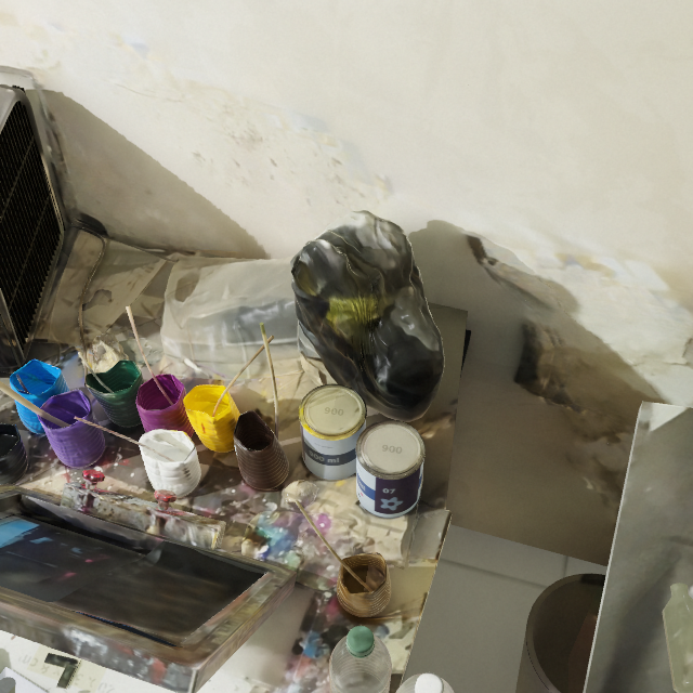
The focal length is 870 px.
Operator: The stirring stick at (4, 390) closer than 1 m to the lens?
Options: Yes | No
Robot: No
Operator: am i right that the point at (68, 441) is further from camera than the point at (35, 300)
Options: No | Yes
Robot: No
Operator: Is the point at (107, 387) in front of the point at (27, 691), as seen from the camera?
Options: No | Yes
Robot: No
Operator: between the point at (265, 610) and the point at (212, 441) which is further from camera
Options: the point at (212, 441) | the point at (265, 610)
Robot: the point at (212, 441)
